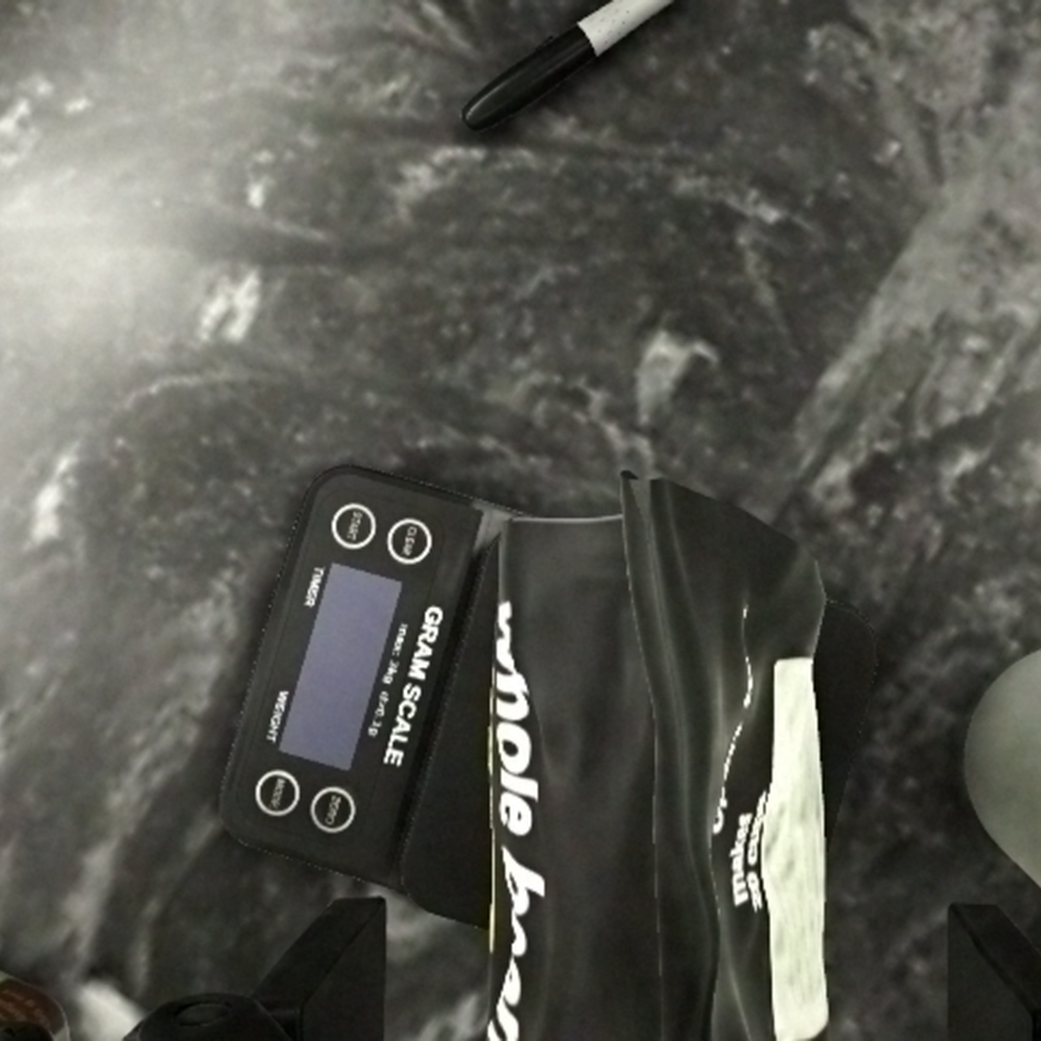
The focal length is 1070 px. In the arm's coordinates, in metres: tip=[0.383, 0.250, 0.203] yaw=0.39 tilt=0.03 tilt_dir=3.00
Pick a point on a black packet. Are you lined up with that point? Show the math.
Black packet: pixel (636, 829)
Spot straight below the gripper: (679, 740)
Gap right in the image ≈ -0.005 m
Gap up in the image ≈ 0.013 m (measured in the arm's xy plane; from this camera angle, the point appears below the landing spot)
Image right, in the arm's axes = (cos(yaw), sin(yaw)) = (cos(0.39), sin(0.39)) = (0.925, 0.380)
Image up, in the arm's axes = (-sin(yaw), cos(yaw)) = (-0.380, 0.925)
Move = gap right × image right + gap up × image up = -0.005 × (0.925, 0.380) + 0.013 × (-0.380, 0.925) = (-0.010, 0.010) m
Target = tip + move = (0.383, 0.250) + (-0.010, 0.010) = (0.373, 0.260) m
Length of the move = √((-0.010)² + 0.010²) = 0.014 m
Lined up (within 0.02 m)? 0.014 < 0.02, so yes
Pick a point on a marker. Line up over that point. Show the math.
Marker: pixel (608, 20)
Spot straight below the gripper: (679, 740)
Gap right in the image ≈ -0.025 m
Gap up in the image ≈ 0.236 m
Image right, in the arm's axes = (cos(yaw), sin(yaw)) = (cos(0.39), sin(0.39)) = (0.925, 0.380)
Image up, in the arm's axes = (-sin(yaw), cos(yaw)) = (-0.380, 0.925)
Move = gap right × image right + gap up × image up = -0.025 × (0.925, 0.380) + 0.236 × (-0.380, 0.925) = (-0.113, 0.209) m
Target = tip + move = (0.383, 0.250) + (-0.113, 0.209) = (0.270, 0.459) m
Length of the move = √((-0.113)² + 0.209²) = 0.238 m
Lined up before moving (within 0.02 m)? 0.238 ≥ 0.02, so no
